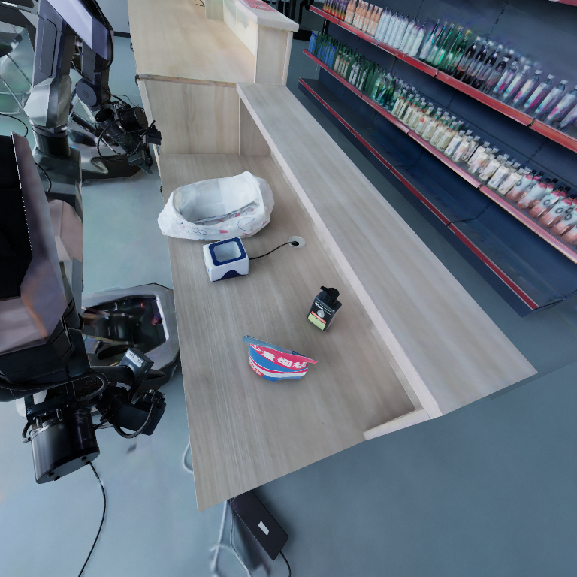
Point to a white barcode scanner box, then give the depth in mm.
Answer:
(226, 256), 701 mm

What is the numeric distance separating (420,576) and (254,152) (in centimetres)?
184.1

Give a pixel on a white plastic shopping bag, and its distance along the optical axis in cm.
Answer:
[218,221], 87.4 cm

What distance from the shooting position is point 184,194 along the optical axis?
0.809 m

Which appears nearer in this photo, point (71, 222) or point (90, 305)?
point (71, 222)

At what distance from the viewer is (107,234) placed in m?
1.727

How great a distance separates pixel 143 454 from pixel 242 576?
1.842 feet

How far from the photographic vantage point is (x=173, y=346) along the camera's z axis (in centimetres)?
111.1

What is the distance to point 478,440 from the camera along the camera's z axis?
51.01 inches

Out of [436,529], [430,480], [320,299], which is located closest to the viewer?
[320,299]

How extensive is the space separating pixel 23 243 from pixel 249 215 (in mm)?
640

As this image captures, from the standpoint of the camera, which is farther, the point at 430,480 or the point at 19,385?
the point at 430,480

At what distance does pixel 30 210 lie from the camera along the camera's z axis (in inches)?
7.15

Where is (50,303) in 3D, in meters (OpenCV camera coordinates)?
(-0.187, 0.012, 0.202)

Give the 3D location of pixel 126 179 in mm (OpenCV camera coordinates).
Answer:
(-1333, -900, 2112)

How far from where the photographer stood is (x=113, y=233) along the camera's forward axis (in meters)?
1.740

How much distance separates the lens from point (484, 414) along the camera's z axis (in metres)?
1.384

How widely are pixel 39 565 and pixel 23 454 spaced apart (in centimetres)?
37.0

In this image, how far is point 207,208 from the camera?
85.8 centimetres
